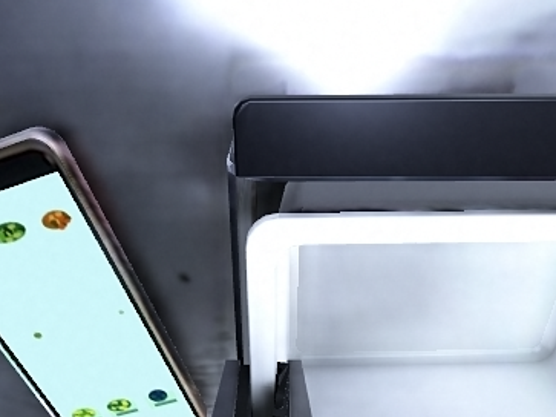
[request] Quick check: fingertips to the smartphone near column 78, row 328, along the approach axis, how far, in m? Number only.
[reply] 0.087
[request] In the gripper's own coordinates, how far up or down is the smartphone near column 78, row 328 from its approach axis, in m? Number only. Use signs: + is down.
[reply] 0.032
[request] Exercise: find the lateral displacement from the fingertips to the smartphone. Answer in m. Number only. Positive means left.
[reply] 0.087
